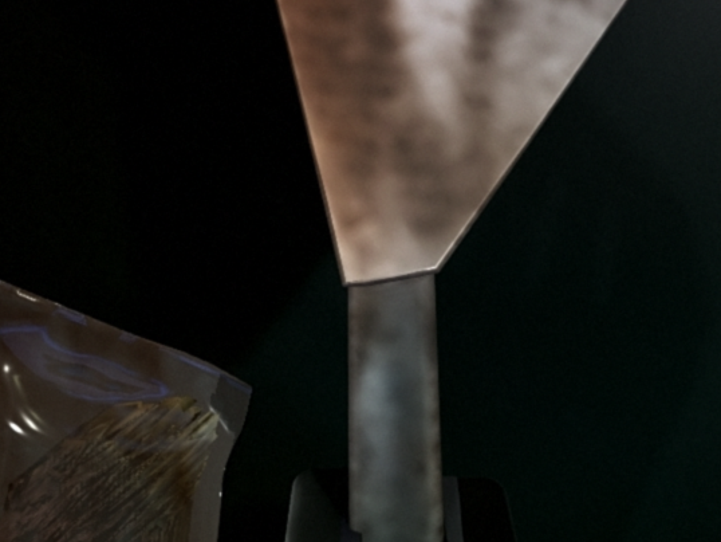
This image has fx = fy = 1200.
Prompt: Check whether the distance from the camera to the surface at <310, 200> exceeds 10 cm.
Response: yep

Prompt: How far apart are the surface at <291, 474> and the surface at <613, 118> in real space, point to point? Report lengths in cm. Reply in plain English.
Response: Measured point to point, the surface at <291, 474> and the surface at <613, 118> are 7.4 cm apart.

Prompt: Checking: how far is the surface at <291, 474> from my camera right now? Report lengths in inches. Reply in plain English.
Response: The distance between the lens and the surface at <291, 474> is 7.5 in.

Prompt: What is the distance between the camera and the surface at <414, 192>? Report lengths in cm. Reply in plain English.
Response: The surface at <414, 192> has a depth from the camera of 9.4 cm.

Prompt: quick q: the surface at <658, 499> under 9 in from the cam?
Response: yep

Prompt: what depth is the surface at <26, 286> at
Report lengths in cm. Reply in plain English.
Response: Along the camera's viewing axis, the surface at <26, 286> is 18.9 cm out.

